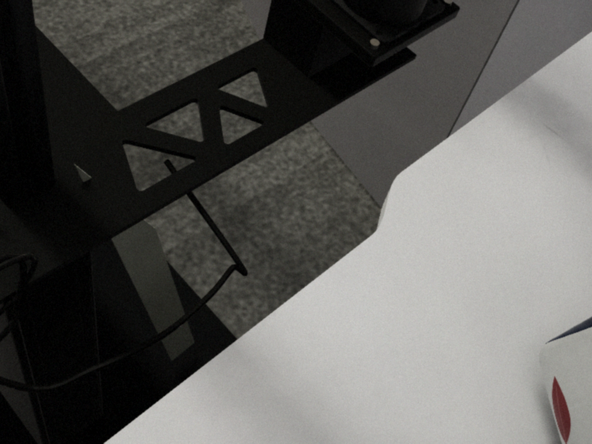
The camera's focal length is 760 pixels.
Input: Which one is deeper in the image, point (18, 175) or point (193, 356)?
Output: point (193, 356)
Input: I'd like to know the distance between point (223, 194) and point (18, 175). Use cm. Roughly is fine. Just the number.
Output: 88
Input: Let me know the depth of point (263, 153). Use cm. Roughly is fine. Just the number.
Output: 148
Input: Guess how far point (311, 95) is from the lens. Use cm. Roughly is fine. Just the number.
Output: 66
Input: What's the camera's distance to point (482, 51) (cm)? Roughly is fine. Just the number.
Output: 107
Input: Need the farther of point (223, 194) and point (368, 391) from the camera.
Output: point (223, 194)
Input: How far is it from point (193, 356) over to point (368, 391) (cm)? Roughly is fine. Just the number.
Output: 62
